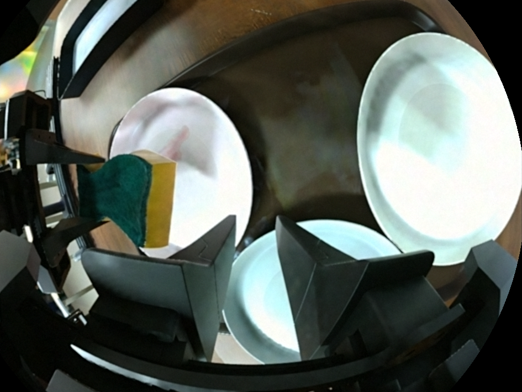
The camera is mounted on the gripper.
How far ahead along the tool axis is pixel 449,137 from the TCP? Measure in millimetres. In the pointing direction, the distance still to close between the jaws and pixel 449,137 is 8 mm.
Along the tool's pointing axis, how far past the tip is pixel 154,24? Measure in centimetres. To be level with pixel 154,24, the gripper must still advance 14.5 cm.
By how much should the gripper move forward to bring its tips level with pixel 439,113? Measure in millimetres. Measured along the approach axis, the fingertips are short of pixel 439,113 by 15 mm.
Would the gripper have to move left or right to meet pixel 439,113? For alignment with pixel 439,113, the direction of travel is right.
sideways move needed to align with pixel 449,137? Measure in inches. Seen from the wrist camera, pixel 449,137 is offset from the fingertips by 6.3 in to the right.
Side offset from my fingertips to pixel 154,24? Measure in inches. Lining my fingers up with pixel 154,24 takes a sideways move of 4.9 in to the left.
